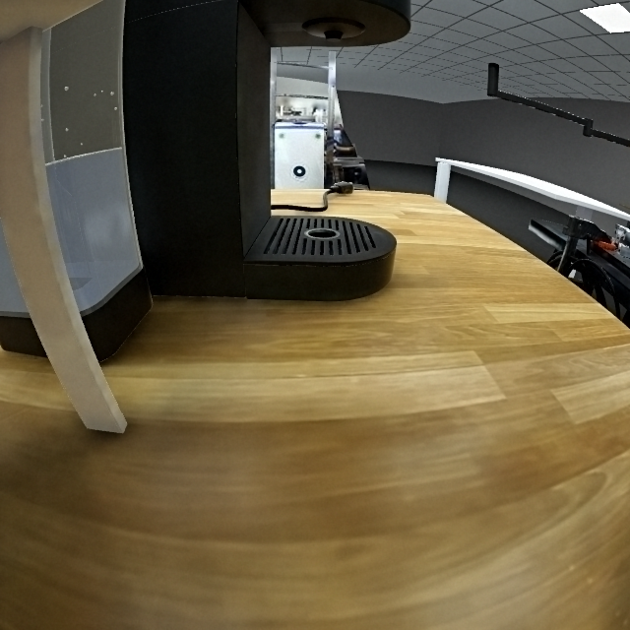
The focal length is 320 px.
Q1. Estimate the extra distance from the camera to the surface at (185, 129) compared with the surface at (209, 535).
1. 6.2 inches
2. 1.3 inches
3. 2.8 inches
4. 0.6 inches
A1. 3. 2.8 inches

Q2. Estimate the extra distance from the camera to the surface at (332, 224) compared with the surface at (262, 517).
1. 4.5 inches
2. 7.2 inches
A2. 2. 7.2 inches

Q3. Estimate the extra distance from the camera to the drip tray at pixel (344, 270) compared with the surface at (622, 484).
1. 16.2 inches
2. 8.8 inches
3. 4.8 inches
4. 29.9 inches
A3. 3. 4.8 inches

Q4. Identify the one closer to the camera: the surface at (400, 561) or the surface at (241, 283).
1. the surface at (400, 561)
2. the surface at (241, 283)
A4. 1. the surface at (400, 561)

Q5. How far is it from the surface at (262, 517) over to the drip tray at pixel (344, 270)?
1. 6.0 inches
2. 4.0 inches
A5. 1. 6.0 inches

